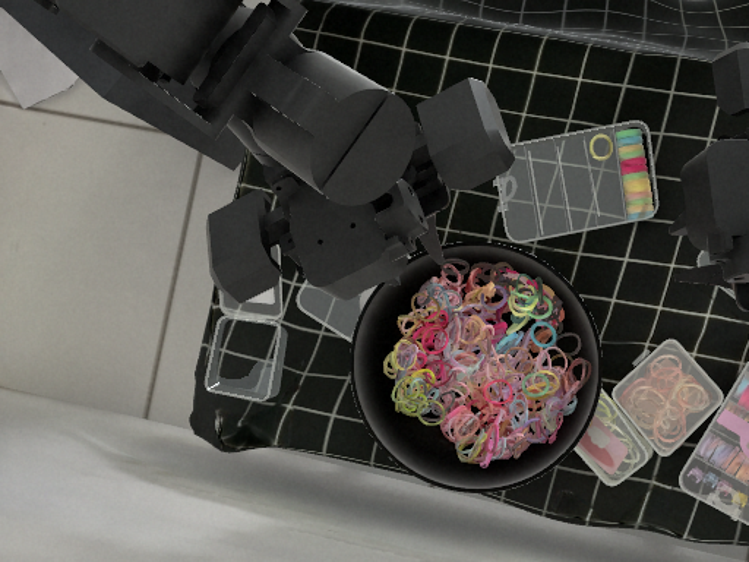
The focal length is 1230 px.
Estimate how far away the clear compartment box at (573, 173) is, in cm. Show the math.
True size ≈ 7.7 cm
Endpoints: (566, 133), (585, 231)
Apparent size = √((585 - 566)² + (231 - 133)²) = 100 px
Distance = focal length × true size / apparent size = 1230 × 7.7 / 100 = 94.7 cm
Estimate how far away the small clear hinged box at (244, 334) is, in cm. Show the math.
True size ≈ 5.8 cm
Endpoints: (215, 330), (286, 341)
Apparent size = √((286 - 215)² + (341 - 330)²) = 72 px
Distance = focal length × true size / apparent size = 1230 × 5.8 / 72 = 99.1 cm
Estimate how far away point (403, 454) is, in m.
0.91
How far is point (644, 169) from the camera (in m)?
0.94
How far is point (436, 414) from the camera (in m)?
0.93
